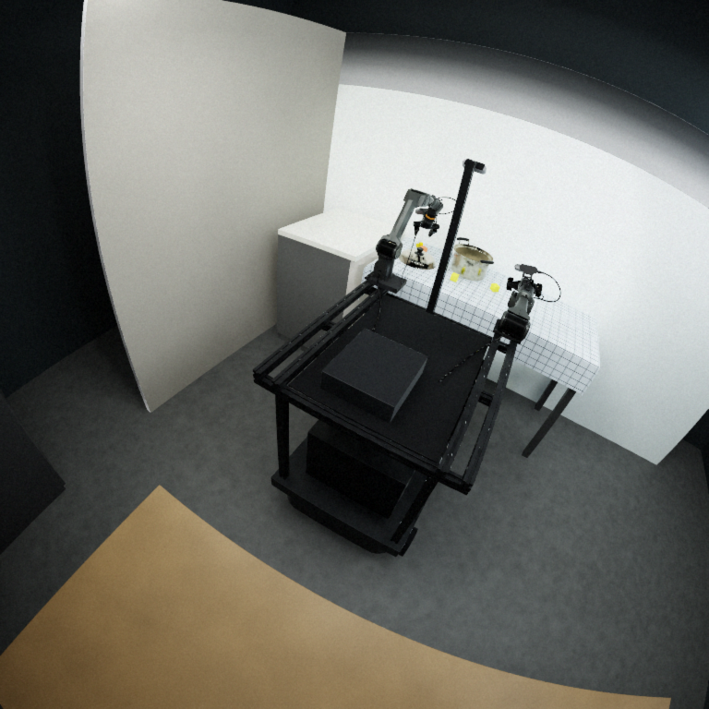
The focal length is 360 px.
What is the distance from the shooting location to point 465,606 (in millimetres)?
1222

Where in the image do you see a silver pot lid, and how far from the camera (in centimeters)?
(427, 263), 180.5 centimeters

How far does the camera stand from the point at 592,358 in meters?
1.417

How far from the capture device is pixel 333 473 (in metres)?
1.276

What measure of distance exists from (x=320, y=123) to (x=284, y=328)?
4.369 feet

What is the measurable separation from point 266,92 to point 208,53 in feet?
1.389

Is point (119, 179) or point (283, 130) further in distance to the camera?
point (283, 130)

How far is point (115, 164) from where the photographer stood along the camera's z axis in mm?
1020

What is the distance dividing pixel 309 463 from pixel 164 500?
2.169 ft

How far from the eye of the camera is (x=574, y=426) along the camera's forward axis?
6.926 feet

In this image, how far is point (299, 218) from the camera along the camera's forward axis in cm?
219.9

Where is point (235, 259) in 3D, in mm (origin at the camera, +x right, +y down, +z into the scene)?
(-658, -524, 1882)

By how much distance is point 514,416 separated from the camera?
6.975ft

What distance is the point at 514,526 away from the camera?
1.536 m

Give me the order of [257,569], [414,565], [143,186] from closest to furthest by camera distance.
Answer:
1. [257,569]
2. [143,186]
3. [414,565]

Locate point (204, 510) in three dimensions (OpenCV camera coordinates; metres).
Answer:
(-0.672, 0.701, 1.418)

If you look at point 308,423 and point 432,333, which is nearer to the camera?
point 432,333

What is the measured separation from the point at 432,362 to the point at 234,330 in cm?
138.9
